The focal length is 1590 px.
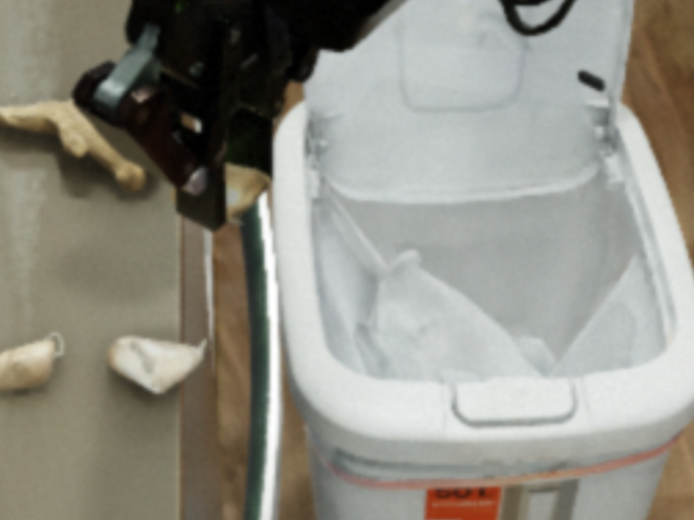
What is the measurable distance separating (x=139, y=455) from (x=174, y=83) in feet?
0.524

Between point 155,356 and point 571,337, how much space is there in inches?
35.88

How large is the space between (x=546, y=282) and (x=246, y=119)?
0.923 meters

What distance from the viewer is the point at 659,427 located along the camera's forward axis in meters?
1.139

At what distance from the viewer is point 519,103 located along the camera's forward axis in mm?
1330

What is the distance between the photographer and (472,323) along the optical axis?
1.392 metres

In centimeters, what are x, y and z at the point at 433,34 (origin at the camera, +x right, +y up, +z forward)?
(7.0, 18.3, 128.4)

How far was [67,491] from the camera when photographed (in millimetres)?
645

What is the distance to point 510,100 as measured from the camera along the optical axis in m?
1.325

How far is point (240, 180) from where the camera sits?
647 mm

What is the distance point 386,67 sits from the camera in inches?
51.22

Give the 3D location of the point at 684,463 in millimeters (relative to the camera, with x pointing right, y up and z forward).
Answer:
(380, -229, 1813)

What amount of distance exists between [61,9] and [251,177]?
27.8 centimetres

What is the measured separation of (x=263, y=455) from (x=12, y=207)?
171mm

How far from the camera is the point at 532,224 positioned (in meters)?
1.482

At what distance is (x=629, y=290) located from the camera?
1.297m

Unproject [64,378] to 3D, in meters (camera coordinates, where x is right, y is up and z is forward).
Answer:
(-0.121, -0.051, 0.687)

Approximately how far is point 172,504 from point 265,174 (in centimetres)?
13.8
